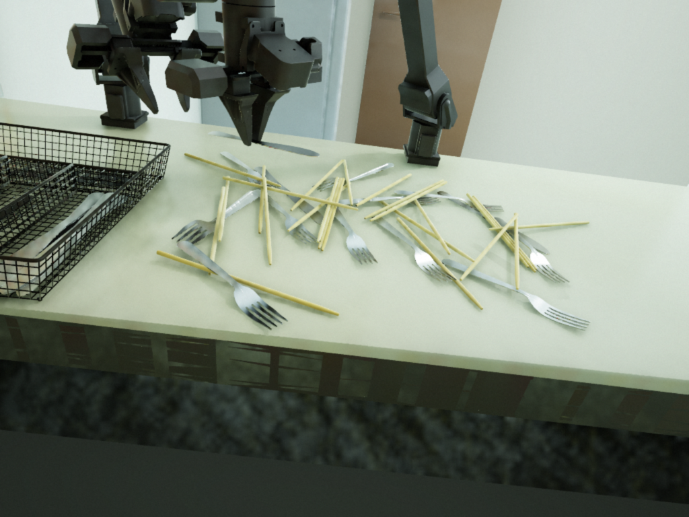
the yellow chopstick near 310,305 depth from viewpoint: 444 mm
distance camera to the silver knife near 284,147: 537 mm
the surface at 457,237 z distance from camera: 619 mm
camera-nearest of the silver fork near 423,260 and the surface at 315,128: the silver fork near 423,260
